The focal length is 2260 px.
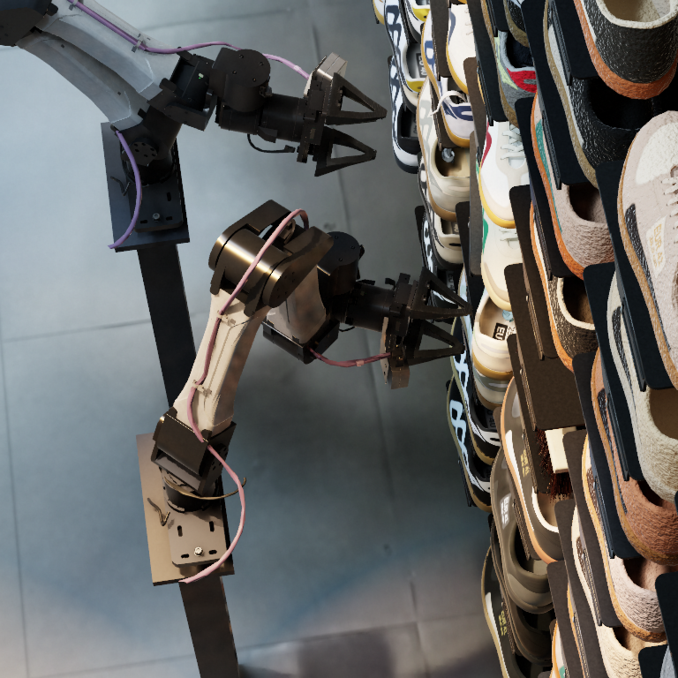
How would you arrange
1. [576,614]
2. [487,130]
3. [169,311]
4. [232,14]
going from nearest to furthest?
[576,614] → [487,130] → [169,311] → [232,14]

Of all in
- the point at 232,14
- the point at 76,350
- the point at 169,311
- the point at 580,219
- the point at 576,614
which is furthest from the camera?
the point at 232,14

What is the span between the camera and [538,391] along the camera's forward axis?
2.513 meters

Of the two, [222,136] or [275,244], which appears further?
[222,136]

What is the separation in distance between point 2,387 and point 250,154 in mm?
602

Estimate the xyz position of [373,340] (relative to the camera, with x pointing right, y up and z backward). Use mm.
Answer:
(58, -2, -3728)

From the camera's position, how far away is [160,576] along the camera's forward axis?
9.291 ft

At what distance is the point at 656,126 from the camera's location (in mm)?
1846

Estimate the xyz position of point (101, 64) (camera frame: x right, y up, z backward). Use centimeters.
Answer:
(-30.8, 35.5, -292.4)

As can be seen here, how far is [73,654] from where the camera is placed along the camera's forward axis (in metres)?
3.471

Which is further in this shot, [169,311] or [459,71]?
[169,311]

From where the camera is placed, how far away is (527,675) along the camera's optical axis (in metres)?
3.196

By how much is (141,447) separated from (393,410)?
2.679 ft

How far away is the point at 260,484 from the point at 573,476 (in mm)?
1376

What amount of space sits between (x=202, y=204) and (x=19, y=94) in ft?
1.340

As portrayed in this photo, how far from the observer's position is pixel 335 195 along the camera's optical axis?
3870 millimetres

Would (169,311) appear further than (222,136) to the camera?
No

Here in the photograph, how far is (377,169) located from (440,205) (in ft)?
2.373

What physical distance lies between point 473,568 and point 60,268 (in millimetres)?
882

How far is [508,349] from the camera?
2.728 meters

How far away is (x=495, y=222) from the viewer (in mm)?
2604

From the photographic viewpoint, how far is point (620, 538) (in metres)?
2.066

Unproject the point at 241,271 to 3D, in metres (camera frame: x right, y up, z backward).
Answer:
(-0.113, 0.078, -2.611)
